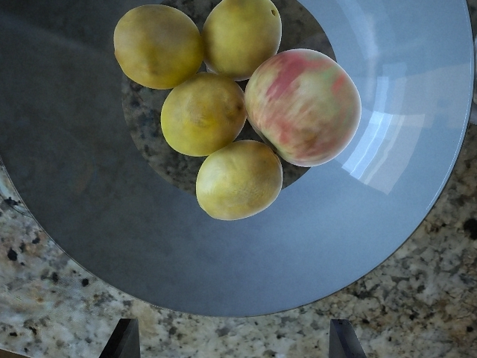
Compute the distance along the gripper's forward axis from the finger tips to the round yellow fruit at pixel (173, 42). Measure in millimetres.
101 mm

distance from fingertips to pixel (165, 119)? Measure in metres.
0.156 m

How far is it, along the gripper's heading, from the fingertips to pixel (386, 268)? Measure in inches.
6.9 in

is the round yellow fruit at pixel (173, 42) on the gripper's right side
No

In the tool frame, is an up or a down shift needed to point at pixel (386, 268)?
Down

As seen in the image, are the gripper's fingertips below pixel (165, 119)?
Yes

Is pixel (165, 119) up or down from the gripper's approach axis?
Up

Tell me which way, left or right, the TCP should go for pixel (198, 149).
Left

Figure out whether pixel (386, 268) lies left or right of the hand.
Right

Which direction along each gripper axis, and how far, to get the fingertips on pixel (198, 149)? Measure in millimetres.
27 mm left, 68 mm up and 113 mm forward

